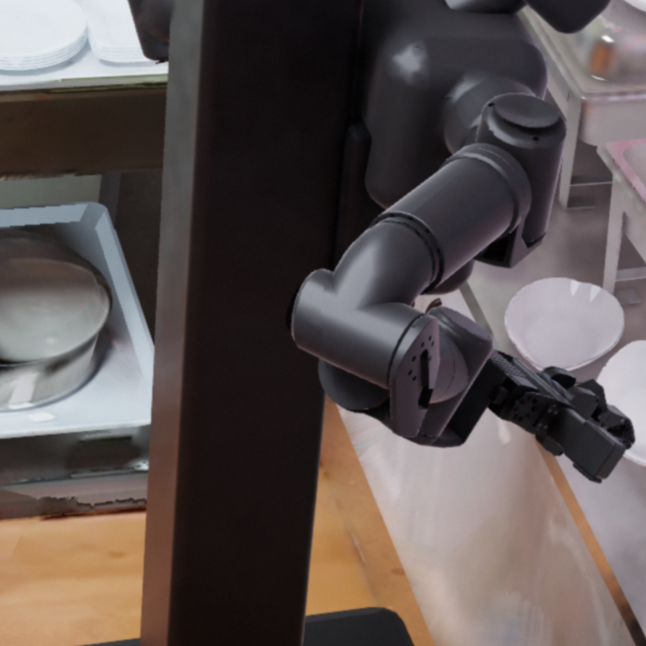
Input: the depth at the spot at pixel (277, 432), in centimeters? Reply in plain English.
Output: It's about 299cm away.
Input: camera to the spot at pixel (405, 69) distance pls
(Unit: centimeters) Reply in plain English.
Output: It's 272cm away.
Input: Determine whether the spot at pixel (211, 54) is positioned at a distance of less than 500cm from the camera. Yes or no?
Output: Yes
Input: Tell me the distance from the viewpoint to the spot at pixel (241, 79). (Unit: centimeters) Reply in plain English.
Output: Depth: 272cm.
Input: From the camera, how far is the spot at pixel (294, 422), in centimeters? Reply in plain English.
Output: Depth: 299cm.
Input: I want to know how far the spot at pixel (231, 336) is from the camera. (Unit: centimeters) Reply in plain English.
Output: Close to 290cm.
